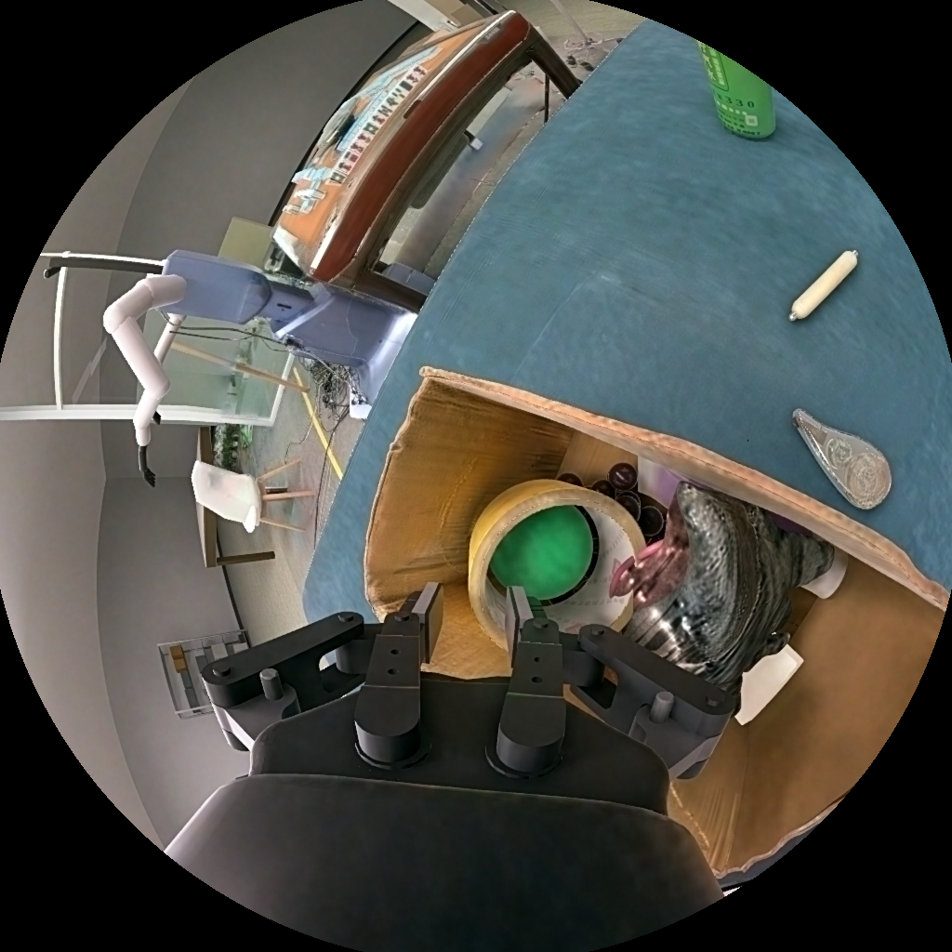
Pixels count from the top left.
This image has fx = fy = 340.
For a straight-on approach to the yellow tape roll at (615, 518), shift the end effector 65 millimeters to the right and 40 millimeters up.
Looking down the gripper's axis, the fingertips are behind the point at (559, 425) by 85 millimeters.
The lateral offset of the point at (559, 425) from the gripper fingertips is 55 millimeters to the right.
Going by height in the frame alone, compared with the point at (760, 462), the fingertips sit lower.
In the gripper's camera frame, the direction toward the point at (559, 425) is up.
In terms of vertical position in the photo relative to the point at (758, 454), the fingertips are further down.
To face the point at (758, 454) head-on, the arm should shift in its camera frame up.
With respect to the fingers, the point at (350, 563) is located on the left.
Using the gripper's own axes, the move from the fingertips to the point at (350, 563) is 199 millimeters to the left, 84 millimeters down and 320 millimeters forward.
